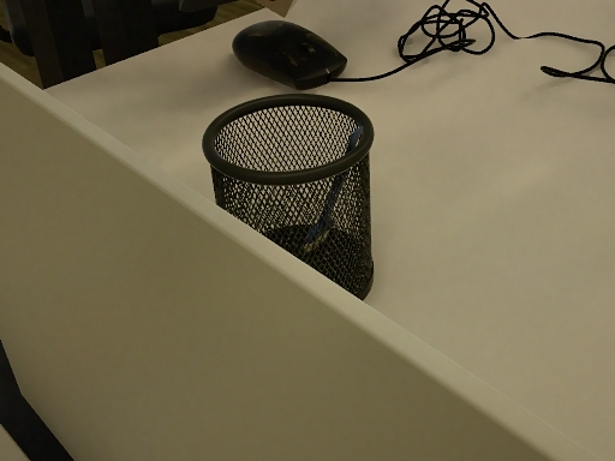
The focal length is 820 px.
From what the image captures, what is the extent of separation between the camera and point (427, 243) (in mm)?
497

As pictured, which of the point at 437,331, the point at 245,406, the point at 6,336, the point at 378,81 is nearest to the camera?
the point at 245,406

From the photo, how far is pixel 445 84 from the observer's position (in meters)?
0.67

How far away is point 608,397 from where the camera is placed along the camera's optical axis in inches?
15.31

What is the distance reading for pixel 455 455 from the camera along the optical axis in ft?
0.50

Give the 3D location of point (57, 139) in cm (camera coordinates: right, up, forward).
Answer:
(-7.6, 2.8, 25.1)

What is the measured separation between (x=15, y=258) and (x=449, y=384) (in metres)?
0.27

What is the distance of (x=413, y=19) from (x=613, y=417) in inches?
19.69

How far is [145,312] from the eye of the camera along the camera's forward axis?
255 millimetres

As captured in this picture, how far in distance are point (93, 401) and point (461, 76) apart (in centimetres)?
43.6

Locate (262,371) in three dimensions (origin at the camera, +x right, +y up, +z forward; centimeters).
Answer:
(-1.1, -3.5, 20.4)

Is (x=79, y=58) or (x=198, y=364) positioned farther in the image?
(x=79, y=58)

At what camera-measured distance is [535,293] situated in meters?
0.45

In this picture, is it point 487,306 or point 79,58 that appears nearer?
point 487,306

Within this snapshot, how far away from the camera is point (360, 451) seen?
0.594ft

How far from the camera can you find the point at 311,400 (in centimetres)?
18.9

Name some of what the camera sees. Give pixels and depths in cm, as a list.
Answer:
- black computer mouse [287, 42]: 68.6 cm
- black mesh pen cup [363, 276]: 47.0 cm
- black mouse cord [404, 58]: 70.7 cm

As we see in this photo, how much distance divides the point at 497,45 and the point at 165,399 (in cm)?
54.4
